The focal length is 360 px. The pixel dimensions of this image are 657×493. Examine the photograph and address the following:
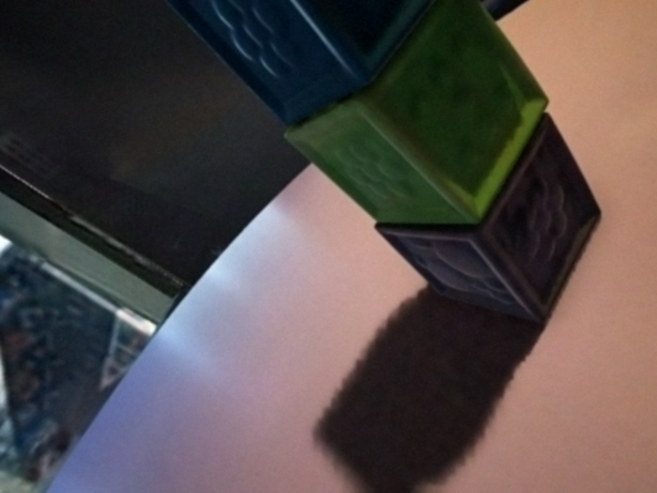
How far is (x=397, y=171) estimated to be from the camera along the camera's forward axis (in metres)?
0.11

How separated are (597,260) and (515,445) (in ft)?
0.24

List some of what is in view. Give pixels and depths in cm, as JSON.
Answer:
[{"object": "grey block", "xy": [513, 274], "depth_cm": 12.1}]

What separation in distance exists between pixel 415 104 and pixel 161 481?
0.29m

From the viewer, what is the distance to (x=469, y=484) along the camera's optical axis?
0.12 meters

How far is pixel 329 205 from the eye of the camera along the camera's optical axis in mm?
363

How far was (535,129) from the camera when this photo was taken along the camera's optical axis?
0.398 feet

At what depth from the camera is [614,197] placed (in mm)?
146

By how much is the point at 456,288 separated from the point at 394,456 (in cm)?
7.4

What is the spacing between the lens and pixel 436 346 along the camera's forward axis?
163 millimetres

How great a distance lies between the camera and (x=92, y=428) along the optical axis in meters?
0.46

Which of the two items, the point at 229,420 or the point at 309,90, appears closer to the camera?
the point at 309,90

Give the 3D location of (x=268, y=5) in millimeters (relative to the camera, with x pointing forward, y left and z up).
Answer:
(88, 14, 58)

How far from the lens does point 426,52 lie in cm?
10.2

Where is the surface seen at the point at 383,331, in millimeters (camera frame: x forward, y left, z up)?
(194, -29, -45)

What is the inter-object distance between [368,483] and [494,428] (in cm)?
5.6

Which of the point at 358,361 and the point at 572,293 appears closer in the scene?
the point at 572,293

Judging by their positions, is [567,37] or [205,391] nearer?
[567,37]
